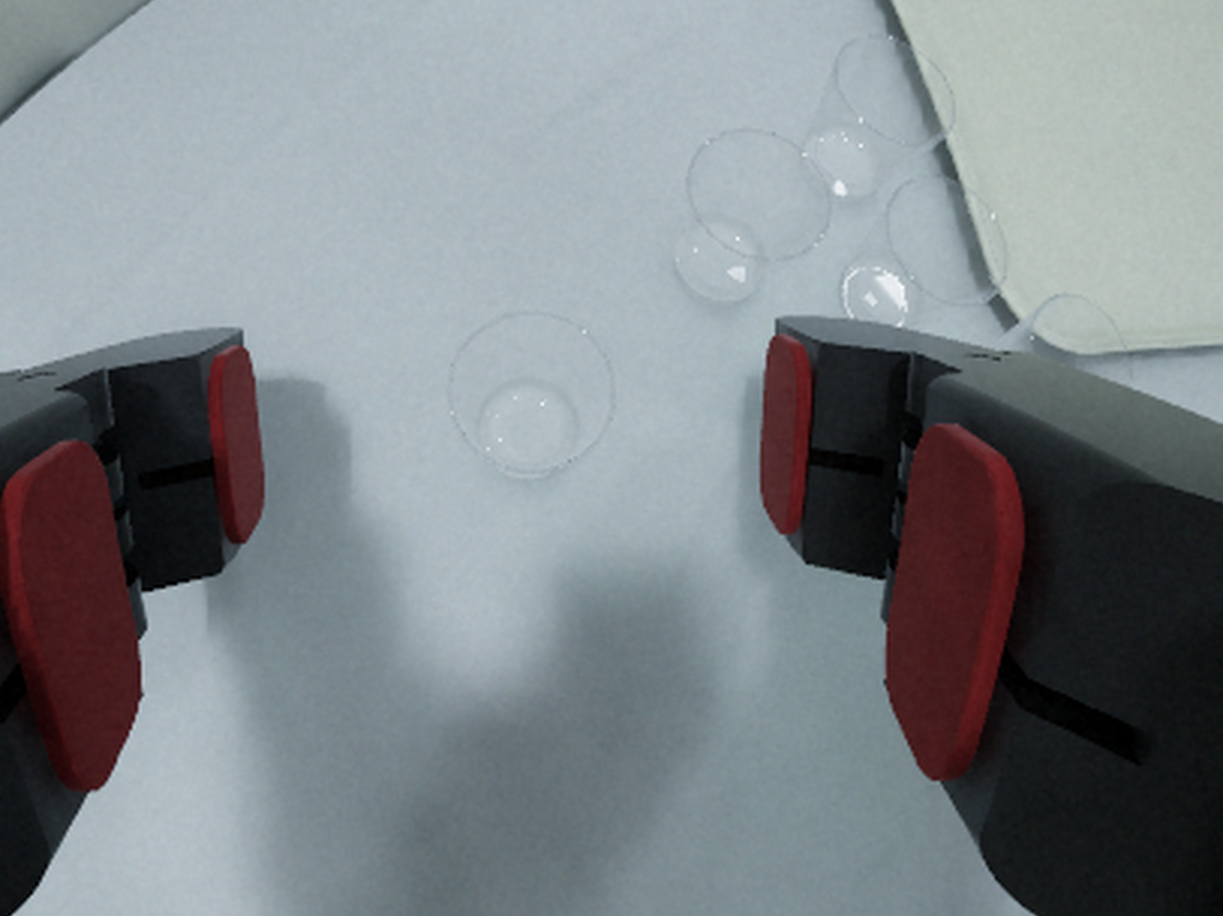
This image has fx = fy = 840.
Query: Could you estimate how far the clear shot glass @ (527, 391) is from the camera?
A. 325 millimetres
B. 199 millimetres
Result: B
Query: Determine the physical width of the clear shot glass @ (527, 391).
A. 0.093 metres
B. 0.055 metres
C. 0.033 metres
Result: C
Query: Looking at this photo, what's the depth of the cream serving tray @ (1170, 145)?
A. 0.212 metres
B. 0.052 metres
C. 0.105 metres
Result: A
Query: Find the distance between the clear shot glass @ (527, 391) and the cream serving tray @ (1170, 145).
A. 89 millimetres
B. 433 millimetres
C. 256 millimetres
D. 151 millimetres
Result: C
